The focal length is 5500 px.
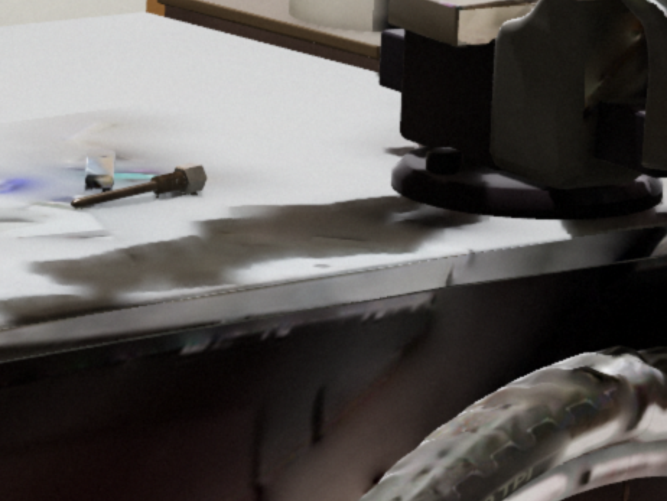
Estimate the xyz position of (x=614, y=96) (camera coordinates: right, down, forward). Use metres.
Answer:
(0.148, -0.081, 2.901)

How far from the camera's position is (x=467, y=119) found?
2.99 meters

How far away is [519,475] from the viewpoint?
2.81 metres

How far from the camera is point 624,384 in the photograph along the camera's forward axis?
2851 millimetres

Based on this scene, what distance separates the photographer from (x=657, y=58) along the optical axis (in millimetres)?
2837

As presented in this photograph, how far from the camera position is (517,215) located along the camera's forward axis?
2.92 m

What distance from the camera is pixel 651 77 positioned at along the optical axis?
2.85m

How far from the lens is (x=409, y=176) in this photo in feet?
9.72

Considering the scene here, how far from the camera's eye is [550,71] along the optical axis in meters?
2.91

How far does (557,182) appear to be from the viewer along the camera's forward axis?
2919mm
